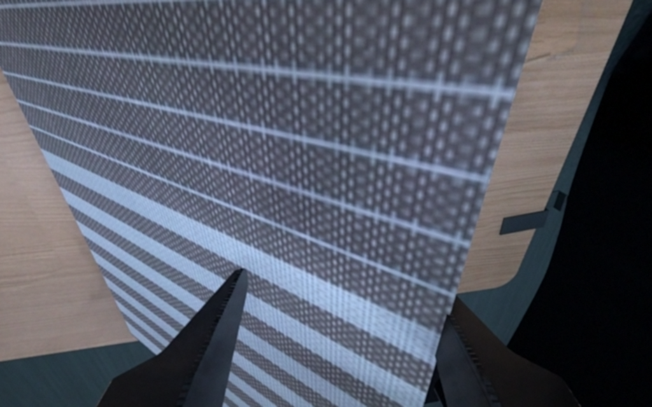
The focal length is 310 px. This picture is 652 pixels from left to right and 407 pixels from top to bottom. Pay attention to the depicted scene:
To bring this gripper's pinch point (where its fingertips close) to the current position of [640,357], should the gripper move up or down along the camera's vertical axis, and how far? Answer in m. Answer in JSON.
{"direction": "down", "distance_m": 0.497}

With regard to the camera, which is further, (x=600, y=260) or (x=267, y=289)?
(x=600, y=260)

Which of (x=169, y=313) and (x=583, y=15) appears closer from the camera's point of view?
(x=169, y=313)

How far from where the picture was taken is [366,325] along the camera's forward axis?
0.080m

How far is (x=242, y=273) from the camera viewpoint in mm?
80

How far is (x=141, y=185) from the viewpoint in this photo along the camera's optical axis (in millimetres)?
117

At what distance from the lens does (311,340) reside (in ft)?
0.325

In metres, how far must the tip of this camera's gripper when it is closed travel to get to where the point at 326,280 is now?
0.004

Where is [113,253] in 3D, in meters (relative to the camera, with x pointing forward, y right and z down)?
(0.176, -0.119, 0.028)

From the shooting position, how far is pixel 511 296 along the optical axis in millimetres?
1403

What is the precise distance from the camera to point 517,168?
0.258 m

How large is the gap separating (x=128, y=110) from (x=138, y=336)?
20.1 centimetres

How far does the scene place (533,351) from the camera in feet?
4.779

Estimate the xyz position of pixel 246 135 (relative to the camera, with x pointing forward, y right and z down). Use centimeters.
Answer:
(7.4, -1.9, -1.6)

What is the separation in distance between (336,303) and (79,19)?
0.363 feet

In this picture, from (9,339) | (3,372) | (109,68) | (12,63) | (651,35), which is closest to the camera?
(109,68)

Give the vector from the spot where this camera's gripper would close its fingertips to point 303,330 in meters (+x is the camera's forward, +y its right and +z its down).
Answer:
(0.014, -0.009, 0.021)

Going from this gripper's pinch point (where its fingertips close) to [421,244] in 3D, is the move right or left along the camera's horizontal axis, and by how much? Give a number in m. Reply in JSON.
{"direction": "right", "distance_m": 0.017}

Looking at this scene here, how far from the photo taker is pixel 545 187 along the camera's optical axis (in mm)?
274

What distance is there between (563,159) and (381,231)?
0.904 ft

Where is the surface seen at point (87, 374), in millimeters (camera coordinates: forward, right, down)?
(1156, -880, 631)

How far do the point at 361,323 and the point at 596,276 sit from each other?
1.451 m

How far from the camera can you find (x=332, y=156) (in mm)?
63

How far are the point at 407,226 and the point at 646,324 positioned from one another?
143.0cm

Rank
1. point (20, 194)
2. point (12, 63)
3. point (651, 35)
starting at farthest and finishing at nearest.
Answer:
point (651, 35)
point (20, 194)
point (12, 63)

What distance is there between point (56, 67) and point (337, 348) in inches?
5.44
